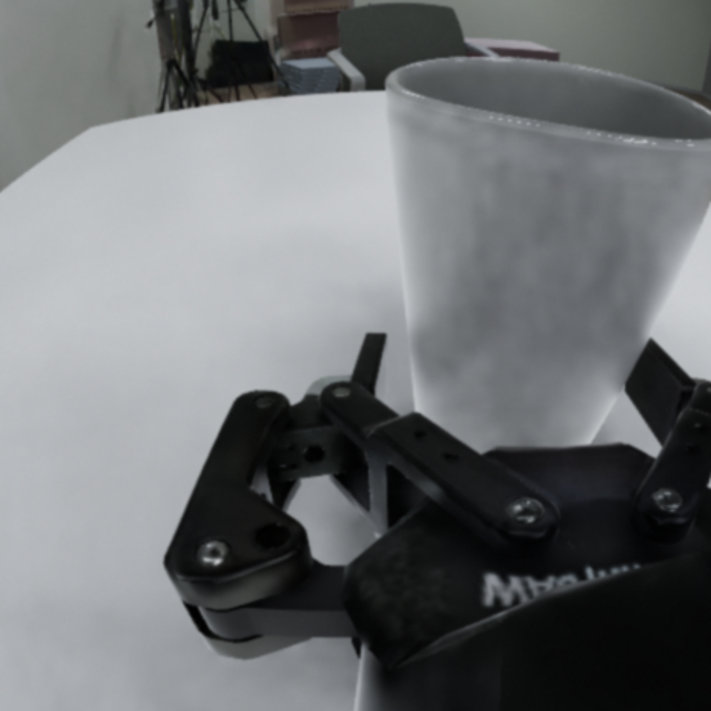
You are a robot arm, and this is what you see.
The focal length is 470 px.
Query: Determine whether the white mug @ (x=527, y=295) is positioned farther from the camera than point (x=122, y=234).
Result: No
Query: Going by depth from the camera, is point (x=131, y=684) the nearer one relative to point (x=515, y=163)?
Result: No
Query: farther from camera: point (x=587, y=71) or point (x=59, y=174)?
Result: Point (x=59, y=174)
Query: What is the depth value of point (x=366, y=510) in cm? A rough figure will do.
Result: Approximately 11 centimeters
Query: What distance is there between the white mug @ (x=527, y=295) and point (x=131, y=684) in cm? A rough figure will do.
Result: Approximately 16 centimeters
